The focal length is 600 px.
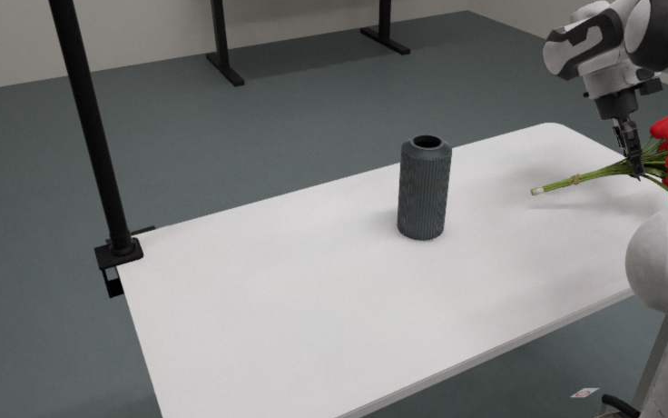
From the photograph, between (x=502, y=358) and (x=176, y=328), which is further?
(x=502, y=358)

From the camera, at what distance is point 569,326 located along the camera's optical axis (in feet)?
6.70

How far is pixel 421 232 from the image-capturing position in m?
1.18

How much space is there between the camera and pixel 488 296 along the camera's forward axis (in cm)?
105.2

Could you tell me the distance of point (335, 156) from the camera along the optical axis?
3.10 m

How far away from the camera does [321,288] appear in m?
1.07

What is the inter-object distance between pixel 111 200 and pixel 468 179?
2.578ft

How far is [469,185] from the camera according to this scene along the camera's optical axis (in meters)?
1.37

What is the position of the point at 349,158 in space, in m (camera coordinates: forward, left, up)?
(3.077, -0.082, 0.260)

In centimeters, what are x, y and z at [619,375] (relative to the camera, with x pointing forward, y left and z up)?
(186.1, -88.6, -51.7)

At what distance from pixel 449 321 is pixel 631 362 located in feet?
3.98

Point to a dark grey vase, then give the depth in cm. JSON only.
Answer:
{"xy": [421, 158], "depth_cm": 109.2}

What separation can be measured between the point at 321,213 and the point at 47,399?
45.06 inches

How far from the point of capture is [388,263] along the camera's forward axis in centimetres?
113.5

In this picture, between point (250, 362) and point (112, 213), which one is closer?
point (250, 362)

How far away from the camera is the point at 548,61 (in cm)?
112.0

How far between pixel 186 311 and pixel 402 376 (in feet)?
1.27
